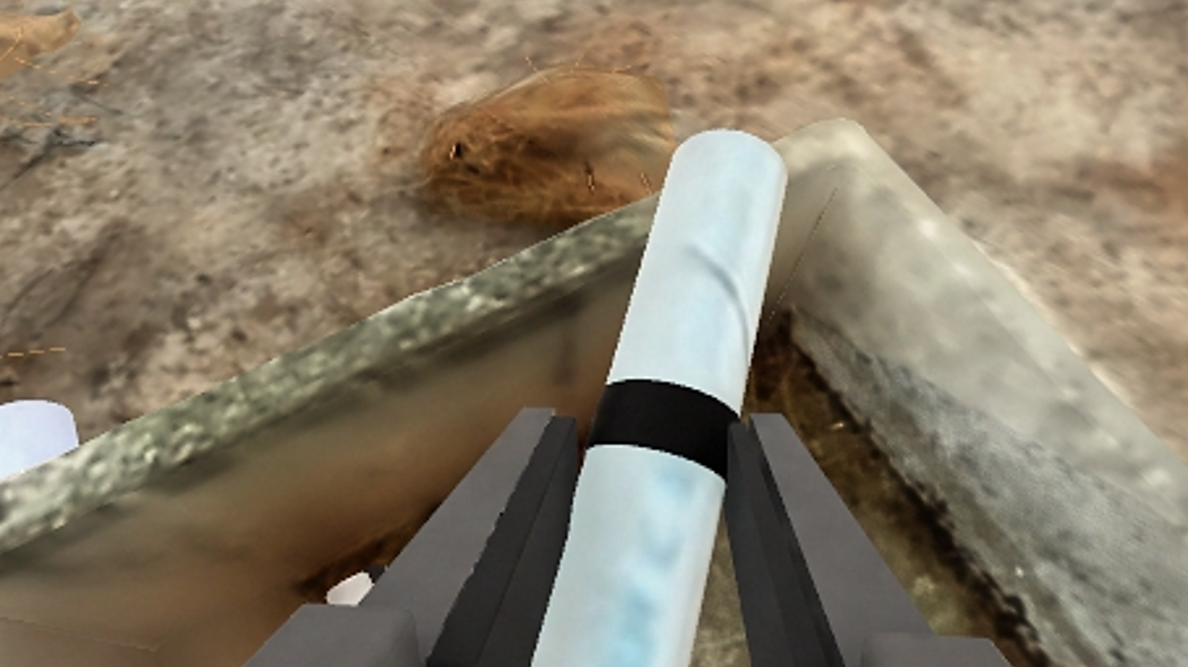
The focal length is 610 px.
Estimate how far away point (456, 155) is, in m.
0.21
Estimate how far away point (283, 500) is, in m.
0.12
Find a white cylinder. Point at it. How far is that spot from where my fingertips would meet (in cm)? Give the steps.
Where the fingertips would meet: pixel (650, 461), depth ≈ 8.0 cm
White cylinder: pixel (624, 576), depth ≈ 6.7 cm
Ahead = object depth − fingertip depth = 6.7 − 8.0 = -1.3 cm
Right of the fingertips ≈ -0.3 cm
Down from the fingertips ≈ 1.2 cm
Straight-line distance = √(ahead² + right² + down²) = √((-1.3)² + (-0.3)² + 1.2²) = 1.8 cm
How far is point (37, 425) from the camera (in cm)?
16.5
